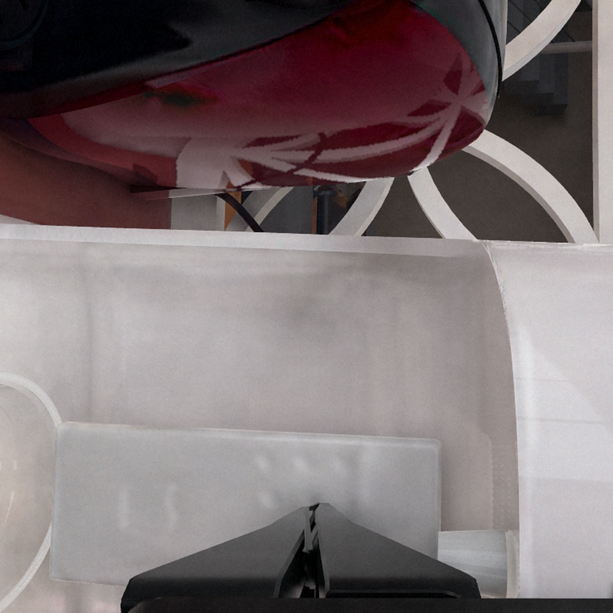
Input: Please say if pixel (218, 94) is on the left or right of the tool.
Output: left
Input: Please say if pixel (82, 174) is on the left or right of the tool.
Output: left
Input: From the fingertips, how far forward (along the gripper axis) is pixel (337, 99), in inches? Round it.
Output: 5
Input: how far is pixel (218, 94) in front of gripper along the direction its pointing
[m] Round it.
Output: 0.13
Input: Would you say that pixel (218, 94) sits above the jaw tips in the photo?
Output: yes
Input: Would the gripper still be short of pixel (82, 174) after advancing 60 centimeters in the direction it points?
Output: no
